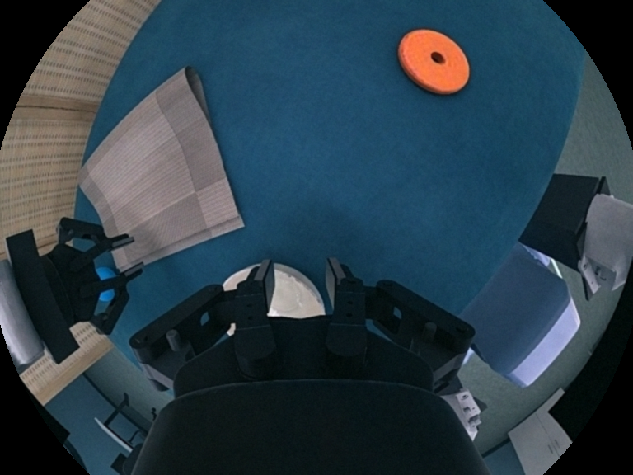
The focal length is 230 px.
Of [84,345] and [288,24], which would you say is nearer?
[288,24]

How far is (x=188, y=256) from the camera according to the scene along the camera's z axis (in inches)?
10.96

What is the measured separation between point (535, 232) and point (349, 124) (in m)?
0.487

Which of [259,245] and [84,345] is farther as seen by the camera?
[84,345]

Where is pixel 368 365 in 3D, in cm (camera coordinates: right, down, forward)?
(1.6, 3.9, 6.0)

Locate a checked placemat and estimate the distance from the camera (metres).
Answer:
(178,176), 0.247 metres

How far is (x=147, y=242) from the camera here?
0.277 metres

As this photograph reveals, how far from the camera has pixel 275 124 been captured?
22.4 centimetres

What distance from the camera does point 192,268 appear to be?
28.2 centimetres

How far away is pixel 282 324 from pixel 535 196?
0.347 m

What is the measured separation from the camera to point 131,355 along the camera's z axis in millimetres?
385

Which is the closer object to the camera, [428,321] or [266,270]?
[428,321]

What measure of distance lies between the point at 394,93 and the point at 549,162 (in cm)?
25.2

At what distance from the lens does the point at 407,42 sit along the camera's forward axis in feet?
0.554

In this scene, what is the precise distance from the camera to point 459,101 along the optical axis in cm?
19.2

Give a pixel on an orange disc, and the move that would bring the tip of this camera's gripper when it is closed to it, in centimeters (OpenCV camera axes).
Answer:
(444, 73), offset (15.1, -20.5, 1.9)

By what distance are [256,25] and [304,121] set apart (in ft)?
0.523

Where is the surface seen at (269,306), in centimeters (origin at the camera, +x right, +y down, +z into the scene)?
(-2.8, 4.1, 12.9)

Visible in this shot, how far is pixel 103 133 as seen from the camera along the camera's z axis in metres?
0.246
